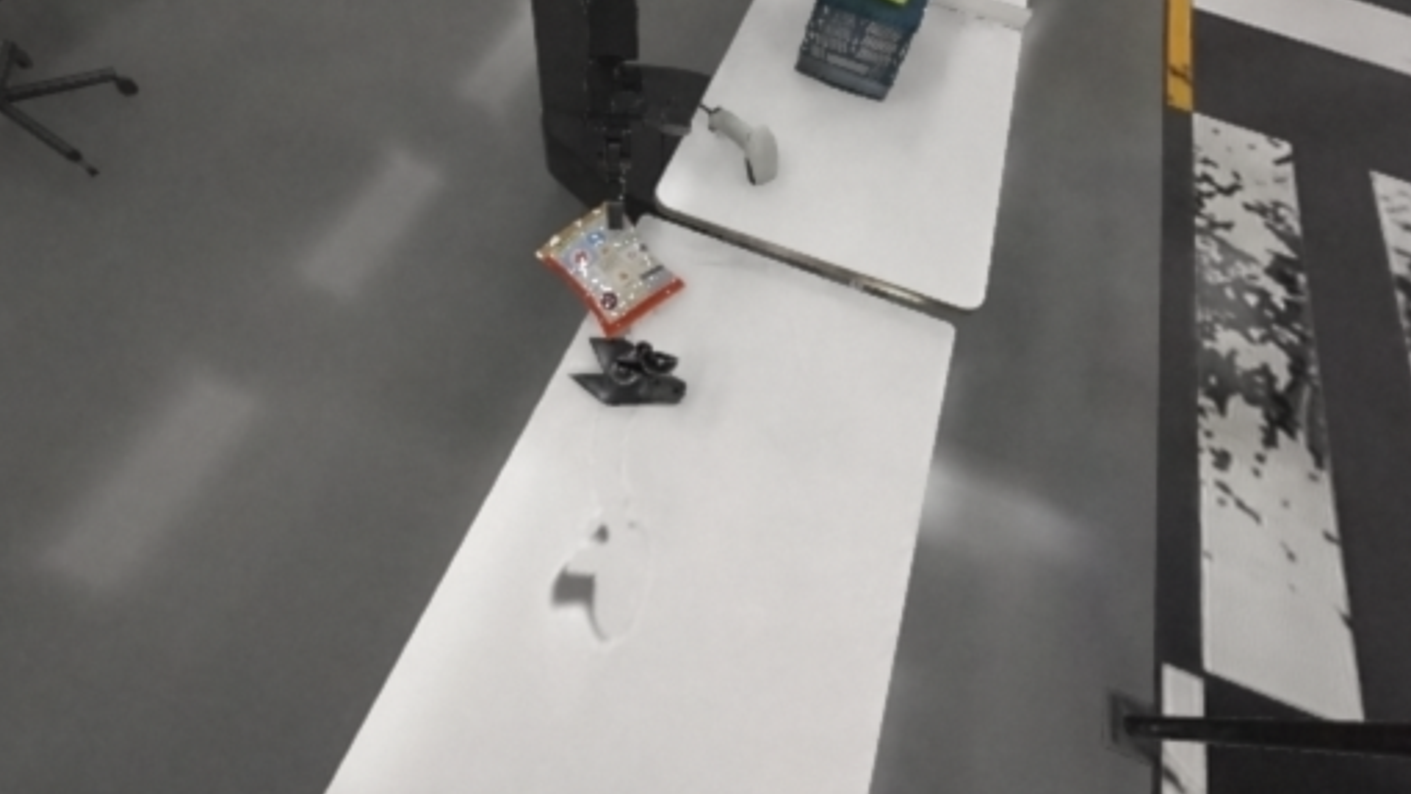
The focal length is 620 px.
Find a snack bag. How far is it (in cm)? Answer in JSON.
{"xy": [598, 275], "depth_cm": 99.1}
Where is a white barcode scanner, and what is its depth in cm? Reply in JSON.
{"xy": [762, 161], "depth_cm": 109.4}
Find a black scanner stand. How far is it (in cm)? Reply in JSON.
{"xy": [654, 372], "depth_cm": 80.7}
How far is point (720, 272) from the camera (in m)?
1.08
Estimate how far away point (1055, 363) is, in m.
1.94
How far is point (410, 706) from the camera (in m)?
0.74
